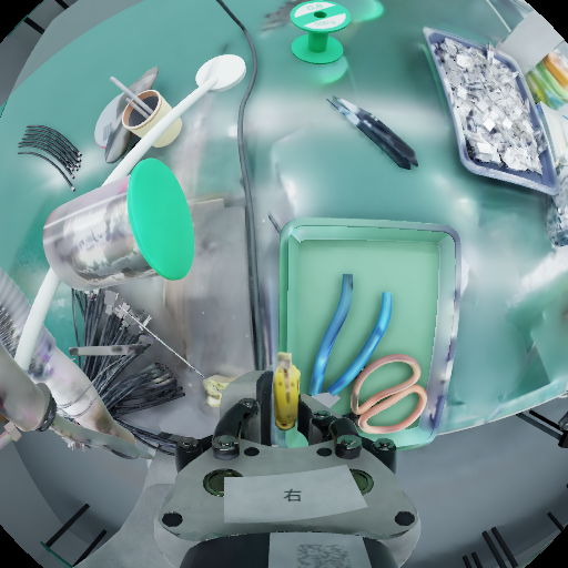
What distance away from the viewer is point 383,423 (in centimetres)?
22.5

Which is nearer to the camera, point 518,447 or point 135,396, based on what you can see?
point 135,396

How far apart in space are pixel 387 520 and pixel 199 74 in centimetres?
37.3

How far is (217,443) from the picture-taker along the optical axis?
7.5 centimetres

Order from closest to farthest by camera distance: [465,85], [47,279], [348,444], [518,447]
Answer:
[348,444] < [47,279] < [465,85] < [518,447]

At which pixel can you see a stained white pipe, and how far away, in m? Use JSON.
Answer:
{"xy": [64, 376], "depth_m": 0.112}

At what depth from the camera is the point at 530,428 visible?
2.888ft

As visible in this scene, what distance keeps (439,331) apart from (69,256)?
28.1 centimetres

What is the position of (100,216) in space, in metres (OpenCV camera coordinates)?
(-0.076, -0.028, 0.085)

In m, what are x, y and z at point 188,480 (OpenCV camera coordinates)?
(-0.029, 0.060, 0.058)

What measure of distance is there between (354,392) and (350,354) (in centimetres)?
3.7

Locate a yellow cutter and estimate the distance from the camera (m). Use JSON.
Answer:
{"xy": [290, 375], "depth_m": 0.145}

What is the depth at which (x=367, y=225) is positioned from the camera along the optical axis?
0.197 m

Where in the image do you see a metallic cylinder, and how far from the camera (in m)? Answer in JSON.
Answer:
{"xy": [132, 234], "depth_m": 0.089}

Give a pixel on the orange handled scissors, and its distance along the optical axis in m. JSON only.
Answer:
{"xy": [369, 412], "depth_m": 0.217}

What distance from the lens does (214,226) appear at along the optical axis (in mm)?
228

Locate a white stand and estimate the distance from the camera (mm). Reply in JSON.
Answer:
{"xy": [21, 389], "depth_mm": 67}

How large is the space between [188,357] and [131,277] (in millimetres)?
150

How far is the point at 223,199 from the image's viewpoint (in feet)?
0.750

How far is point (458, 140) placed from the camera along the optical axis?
17.8 centimetres

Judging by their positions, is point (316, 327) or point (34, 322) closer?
point (34, 322)

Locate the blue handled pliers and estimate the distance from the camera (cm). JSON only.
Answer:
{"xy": [337, 323], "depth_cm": 21.2}

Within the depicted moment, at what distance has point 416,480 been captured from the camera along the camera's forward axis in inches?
38.35
